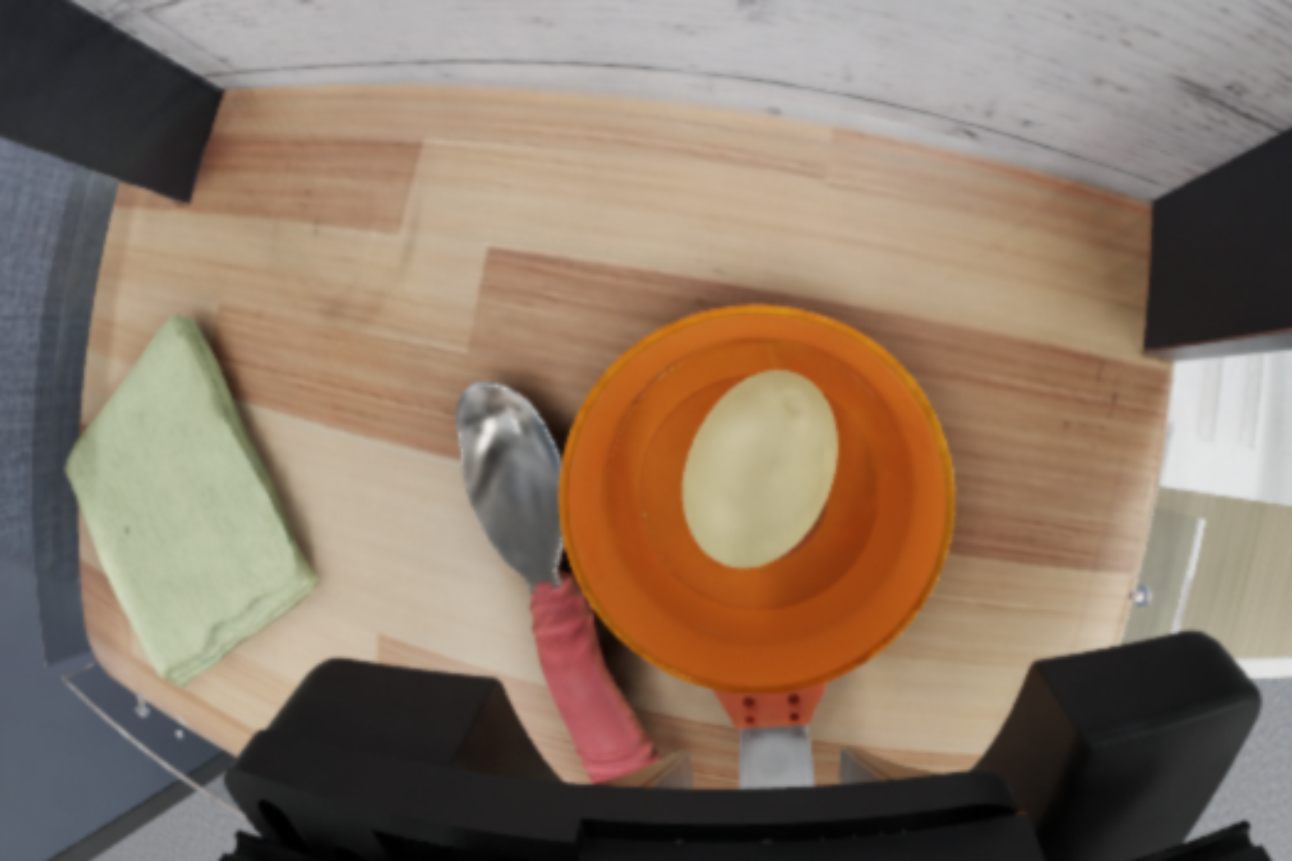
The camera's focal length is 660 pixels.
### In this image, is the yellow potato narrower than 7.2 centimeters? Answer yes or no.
yes

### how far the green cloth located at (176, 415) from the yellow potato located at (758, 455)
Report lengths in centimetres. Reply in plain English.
The distance is about 19.6 centimeters.

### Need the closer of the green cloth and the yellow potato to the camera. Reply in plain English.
The yellow potato is closer.

